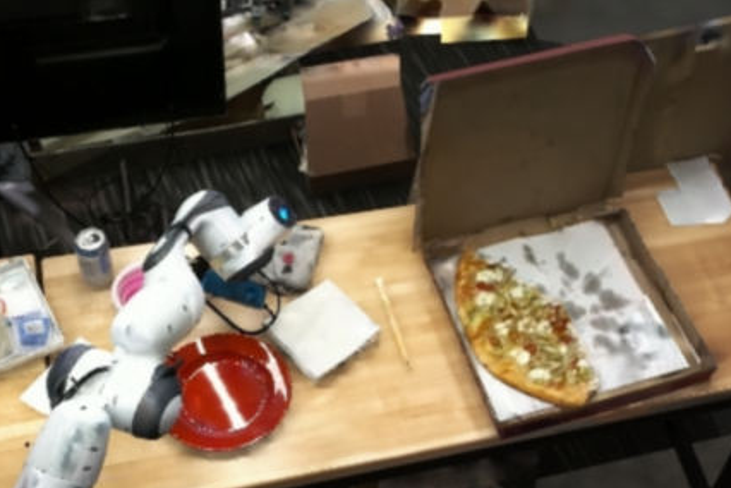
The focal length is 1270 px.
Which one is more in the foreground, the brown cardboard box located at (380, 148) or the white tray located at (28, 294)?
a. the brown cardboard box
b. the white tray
b
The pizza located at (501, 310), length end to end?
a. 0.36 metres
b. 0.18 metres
a
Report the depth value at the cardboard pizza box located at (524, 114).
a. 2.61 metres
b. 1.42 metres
a
